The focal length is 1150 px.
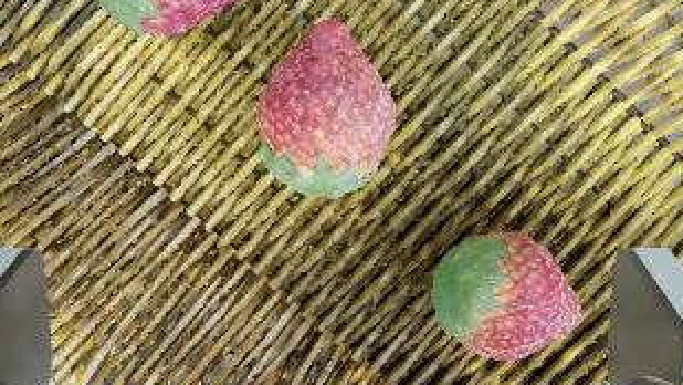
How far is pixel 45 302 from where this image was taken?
169mm

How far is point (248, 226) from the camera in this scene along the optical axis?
0.30 metres

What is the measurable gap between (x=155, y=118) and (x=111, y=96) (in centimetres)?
1.2

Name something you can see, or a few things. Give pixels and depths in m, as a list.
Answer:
- brown wicker basket [20, 49]: 0.282 m
- red strawberry [518, 302]: 0.270 m

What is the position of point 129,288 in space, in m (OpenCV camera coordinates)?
(-0.054, 0.025, 0.295)

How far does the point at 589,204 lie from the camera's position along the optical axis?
0.29m

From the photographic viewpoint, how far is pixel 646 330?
149mm

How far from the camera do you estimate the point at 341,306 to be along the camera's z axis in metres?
0.30

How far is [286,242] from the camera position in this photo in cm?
30.1

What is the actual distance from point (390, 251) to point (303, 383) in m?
0.04

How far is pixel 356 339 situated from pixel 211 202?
5.5cm

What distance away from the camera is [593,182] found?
0.956 feet

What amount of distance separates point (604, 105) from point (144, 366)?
0.440 ft

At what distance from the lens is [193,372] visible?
0.30m

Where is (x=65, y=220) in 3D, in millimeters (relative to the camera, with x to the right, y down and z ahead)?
(-69, 7, 290)
